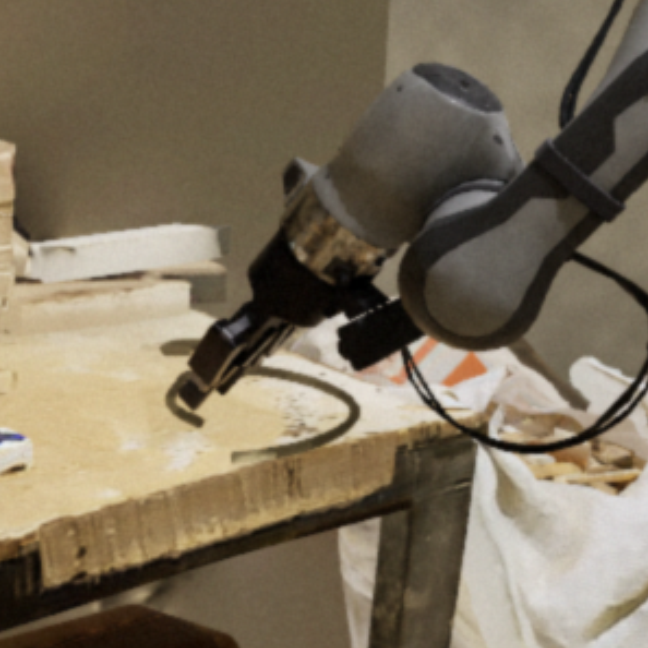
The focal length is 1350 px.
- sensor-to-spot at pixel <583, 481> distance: 1.5 m
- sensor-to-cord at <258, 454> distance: 1.1 m
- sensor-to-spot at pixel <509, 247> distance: 0.9 m
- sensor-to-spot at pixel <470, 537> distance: 1.3 m
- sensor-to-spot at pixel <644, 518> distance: 1.3 m
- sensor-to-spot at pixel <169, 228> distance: 1.6 m
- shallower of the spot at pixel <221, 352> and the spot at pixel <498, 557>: the spot at pixel <221, 352>
